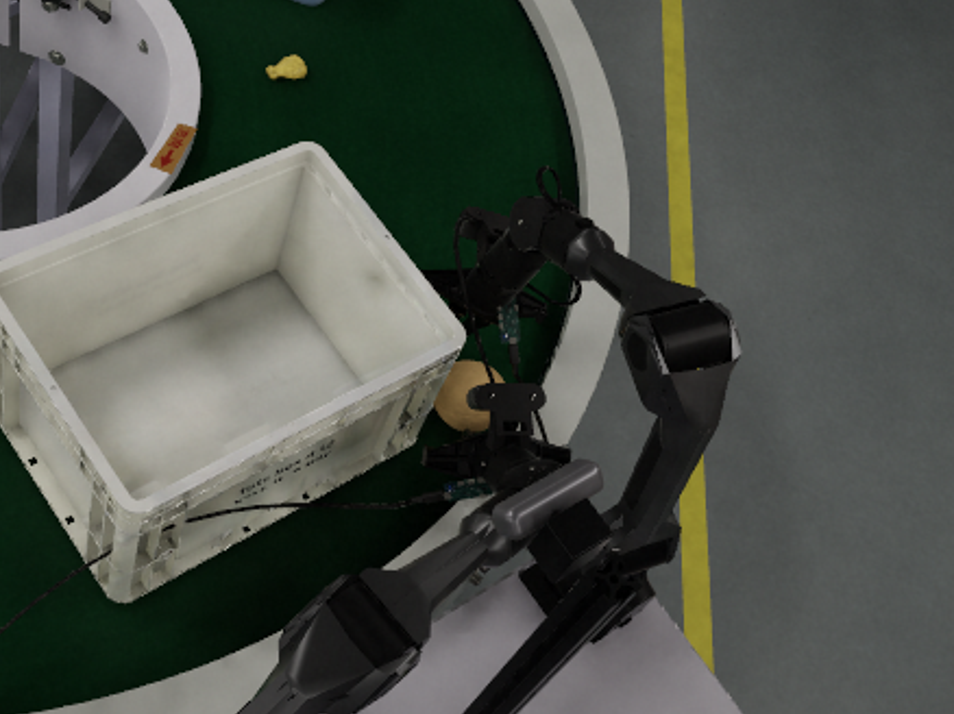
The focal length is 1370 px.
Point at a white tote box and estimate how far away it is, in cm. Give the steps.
Location: (334, 331)
Opposite edges: (19, 456), (398, 245)
Apparent span = √((398 − 19)² + (456 − 245)²) = 434 px
Physical span ≈ 46.1 cm
Depth = focal length × physical span ÷ apparent span = 1370 × 46.1 ÷ 434 = 145.5 cm
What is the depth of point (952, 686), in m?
2.558
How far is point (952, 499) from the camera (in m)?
2.797
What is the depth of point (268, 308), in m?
1.635
